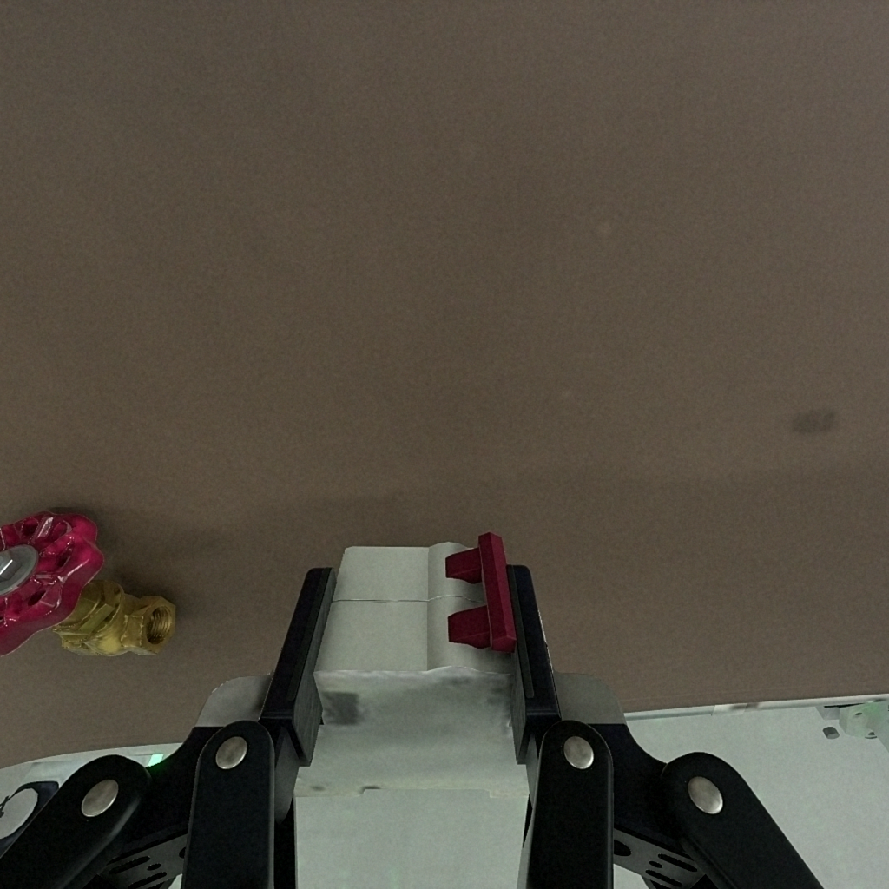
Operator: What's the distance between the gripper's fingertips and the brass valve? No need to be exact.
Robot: 15 cm.
